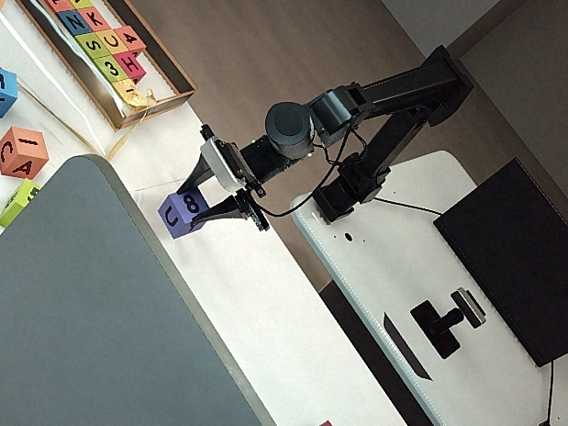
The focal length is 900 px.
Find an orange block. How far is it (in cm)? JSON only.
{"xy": [129, 39], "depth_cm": 156.1}
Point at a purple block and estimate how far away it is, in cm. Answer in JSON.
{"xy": [172, 218], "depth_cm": 127.2}
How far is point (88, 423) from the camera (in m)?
0.897
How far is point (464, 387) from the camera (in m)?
1.683
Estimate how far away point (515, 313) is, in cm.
191.5
